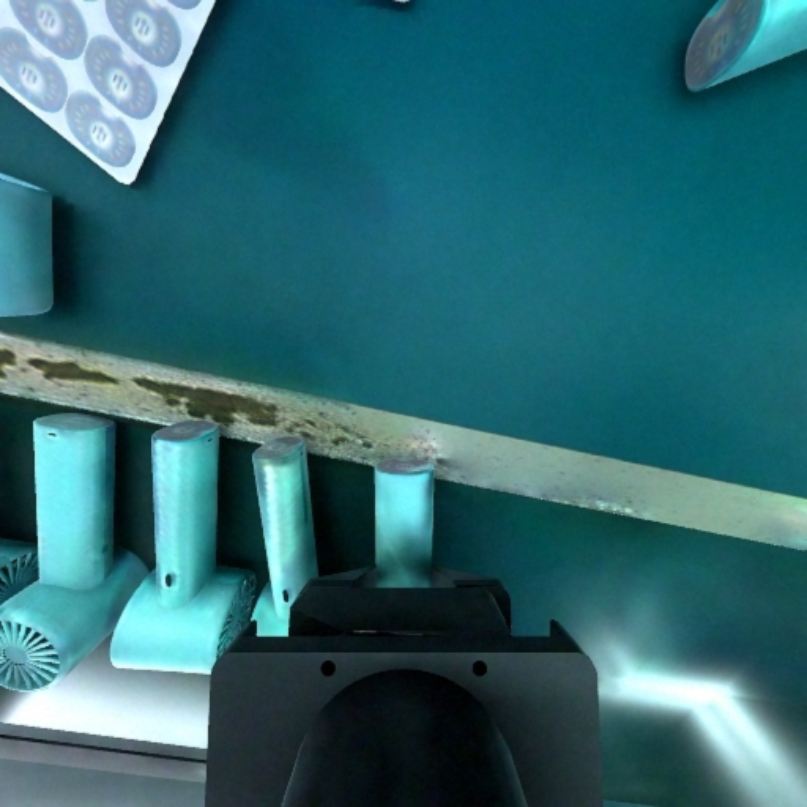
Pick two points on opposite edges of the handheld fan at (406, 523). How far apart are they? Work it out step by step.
Physical span ≈ 3.0 cm
Opposite edges: (375, 523), (433, 523)
Apparent span = 433 - 375 = 58 px
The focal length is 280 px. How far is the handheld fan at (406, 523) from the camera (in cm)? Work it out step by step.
Depth = focal length · physical span / apparent span = 280 · 3.0 / 58 = 14.5 cm
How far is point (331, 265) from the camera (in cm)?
14.1
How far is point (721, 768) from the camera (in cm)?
28.2
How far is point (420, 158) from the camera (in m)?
0.127
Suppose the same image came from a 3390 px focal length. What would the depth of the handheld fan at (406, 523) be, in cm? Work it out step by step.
Depth = focal length · physical span / apparent span = 3390 · 3.0 / 58 = 175.3 cm
